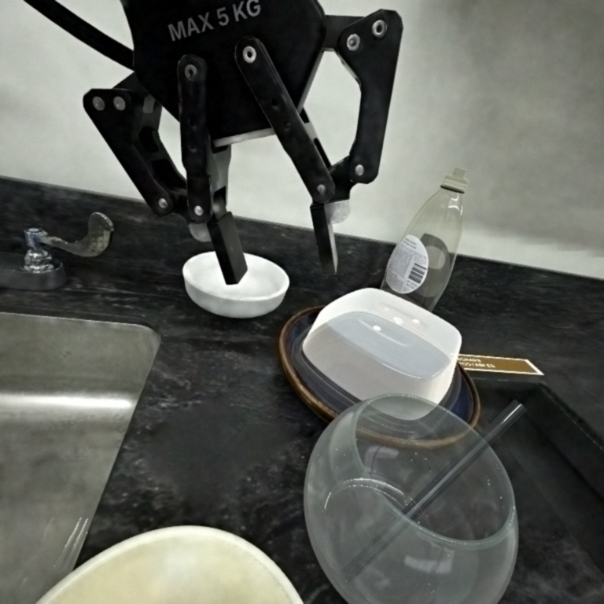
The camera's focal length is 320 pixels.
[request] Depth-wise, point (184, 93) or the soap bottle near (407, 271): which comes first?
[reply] point (184, 93)
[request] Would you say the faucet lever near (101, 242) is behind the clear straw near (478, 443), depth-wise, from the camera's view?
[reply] yes
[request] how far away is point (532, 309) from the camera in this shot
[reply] approximately 63.0 cm
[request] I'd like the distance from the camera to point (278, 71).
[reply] approximately 13.0 cm
